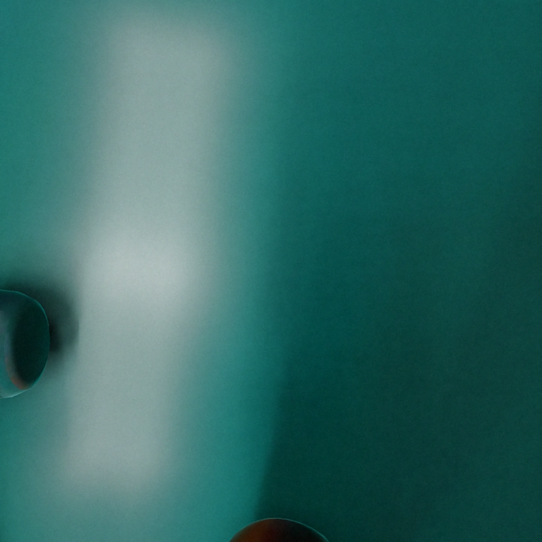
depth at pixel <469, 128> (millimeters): 121
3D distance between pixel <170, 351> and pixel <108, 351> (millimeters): 16
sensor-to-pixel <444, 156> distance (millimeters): 122
